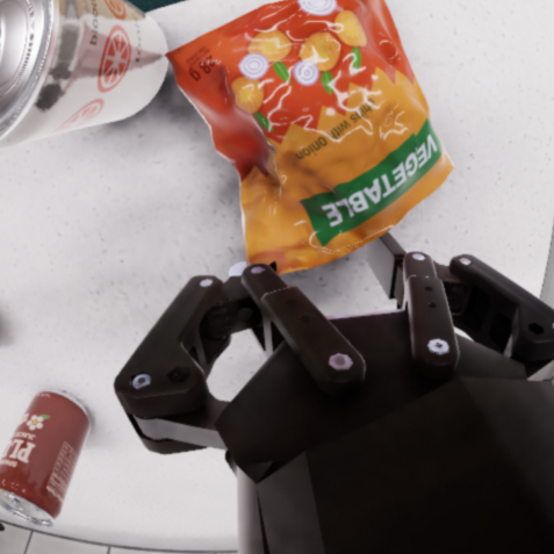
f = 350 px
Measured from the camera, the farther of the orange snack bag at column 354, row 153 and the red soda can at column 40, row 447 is the red soda can.
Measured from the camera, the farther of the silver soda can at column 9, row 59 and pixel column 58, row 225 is pixel column 58, row 225.
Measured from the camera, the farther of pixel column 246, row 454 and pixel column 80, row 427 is pixel column 80, row 427.
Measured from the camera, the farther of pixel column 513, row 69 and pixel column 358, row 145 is pixel column 513, row 69.
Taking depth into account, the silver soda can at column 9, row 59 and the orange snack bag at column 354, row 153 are 0.113 meters apart.
